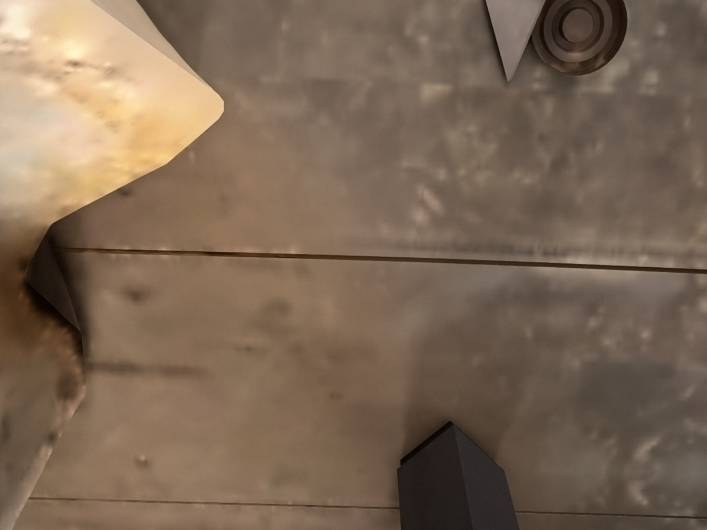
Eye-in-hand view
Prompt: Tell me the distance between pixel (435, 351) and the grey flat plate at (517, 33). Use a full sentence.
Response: The straight-line distance between pixel (435, 351) and the grey flat plate at (517, 33) is 204 mm.

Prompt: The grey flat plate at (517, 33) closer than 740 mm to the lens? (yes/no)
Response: Yes.

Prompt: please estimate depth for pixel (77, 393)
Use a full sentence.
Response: Along the camera's viewing axis, pixel (77, 393) is 516 mm out.

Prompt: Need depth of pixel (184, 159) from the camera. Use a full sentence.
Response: Pixel (184, 159) has a depth from the camera of 491 mm.

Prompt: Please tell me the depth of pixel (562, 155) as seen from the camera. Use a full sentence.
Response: Pixel (562, 155) appears at a camera distance of 488 mm.

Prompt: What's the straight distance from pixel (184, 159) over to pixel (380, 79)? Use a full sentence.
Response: Measured point to point, pixel (184, 159) and pixel (380, 79) are 123 mm apart.

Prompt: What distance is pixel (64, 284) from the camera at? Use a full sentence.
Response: The camera is separated from pixel (64, 284) by 515 mm.

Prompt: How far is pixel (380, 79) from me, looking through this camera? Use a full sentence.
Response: From where the picture was taken, pixel (380, 79) is about 472 mm away.

